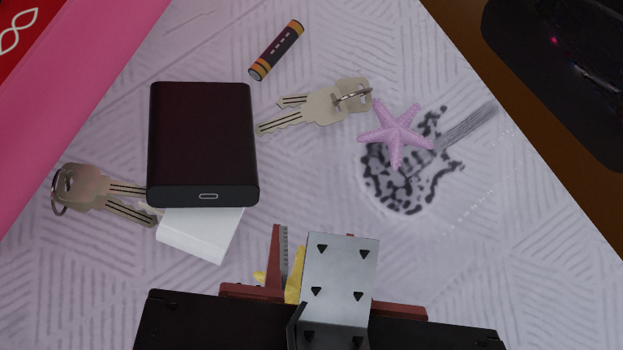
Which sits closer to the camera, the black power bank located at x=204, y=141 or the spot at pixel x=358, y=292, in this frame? The spot at pixel x=358, y=292
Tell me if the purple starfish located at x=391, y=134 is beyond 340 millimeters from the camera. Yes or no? Yes
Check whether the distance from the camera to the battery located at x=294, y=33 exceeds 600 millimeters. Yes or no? No
